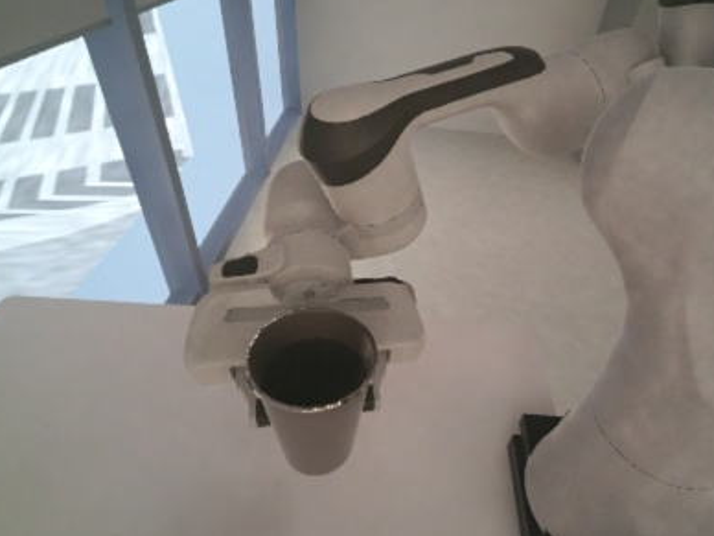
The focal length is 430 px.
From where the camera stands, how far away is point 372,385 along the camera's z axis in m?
0.360

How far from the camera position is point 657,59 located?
419mm

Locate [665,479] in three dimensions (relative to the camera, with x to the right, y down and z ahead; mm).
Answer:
(217, 149, 274)

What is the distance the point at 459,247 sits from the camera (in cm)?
204.9

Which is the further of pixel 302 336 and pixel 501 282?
pixel 501 282

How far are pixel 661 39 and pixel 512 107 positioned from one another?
0.182m

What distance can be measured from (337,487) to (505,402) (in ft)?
0.754

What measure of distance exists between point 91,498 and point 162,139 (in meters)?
1.110

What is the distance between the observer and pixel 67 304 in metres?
0.665

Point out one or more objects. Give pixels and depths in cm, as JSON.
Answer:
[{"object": "dark grey metal cup", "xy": [310, 413], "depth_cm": 28.2}]

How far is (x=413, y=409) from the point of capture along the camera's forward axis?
1.736 feet

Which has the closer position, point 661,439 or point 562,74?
point 661,439

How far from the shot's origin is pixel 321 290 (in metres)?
0.401

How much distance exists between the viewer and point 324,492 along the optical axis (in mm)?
457

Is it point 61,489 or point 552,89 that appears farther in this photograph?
point 61,489

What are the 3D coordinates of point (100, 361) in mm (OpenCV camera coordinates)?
(-309, 117, 589)

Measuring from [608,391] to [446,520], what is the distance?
0.758 feet

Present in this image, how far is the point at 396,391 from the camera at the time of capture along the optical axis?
550 millimetres
